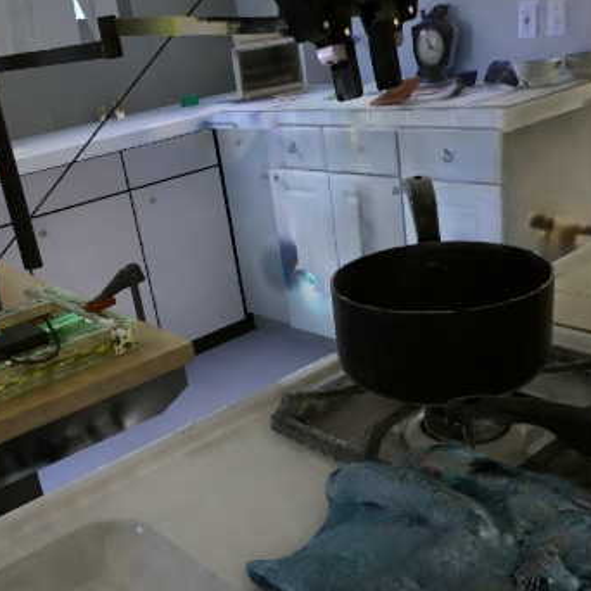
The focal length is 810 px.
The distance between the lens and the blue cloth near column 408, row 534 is 475 mm.
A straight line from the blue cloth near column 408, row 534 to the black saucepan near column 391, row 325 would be 185 mm long.
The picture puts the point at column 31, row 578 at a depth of 558 mm.
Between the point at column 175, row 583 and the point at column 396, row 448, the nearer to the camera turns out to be the point at column 175, row 583.
